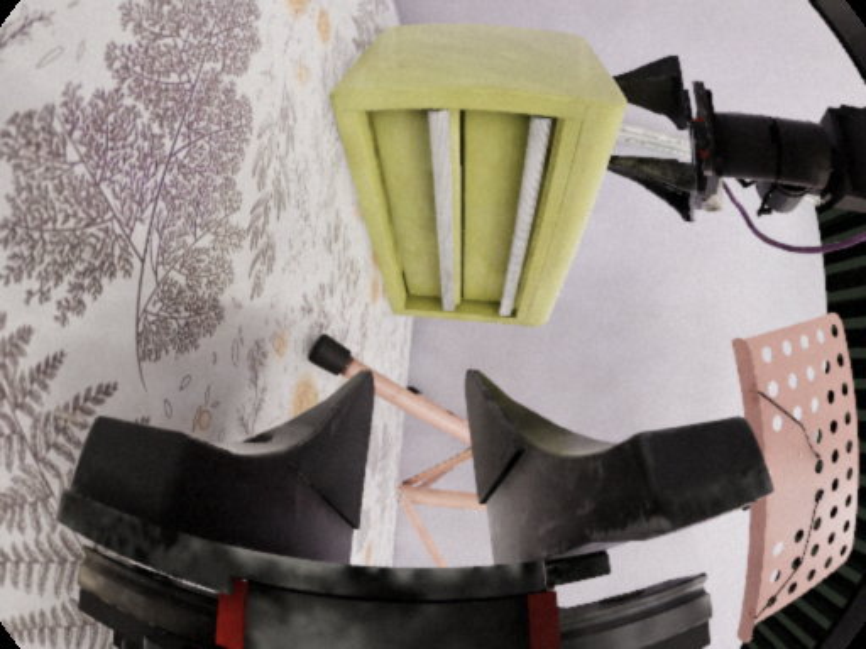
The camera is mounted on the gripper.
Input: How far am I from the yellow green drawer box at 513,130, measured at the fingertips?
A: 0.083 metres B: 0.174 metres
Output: B
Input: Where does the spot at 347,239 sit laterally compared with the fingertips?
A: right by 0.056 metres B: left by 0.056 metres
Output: B
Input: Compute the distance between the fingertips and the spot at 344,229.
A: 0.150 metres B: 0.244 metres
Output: A
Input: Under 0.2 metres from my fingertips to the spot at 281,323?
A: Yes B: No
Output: A
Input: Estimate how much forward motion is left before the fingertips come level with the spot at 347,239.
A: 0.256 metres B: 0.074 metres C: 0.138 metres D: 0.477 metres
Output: C
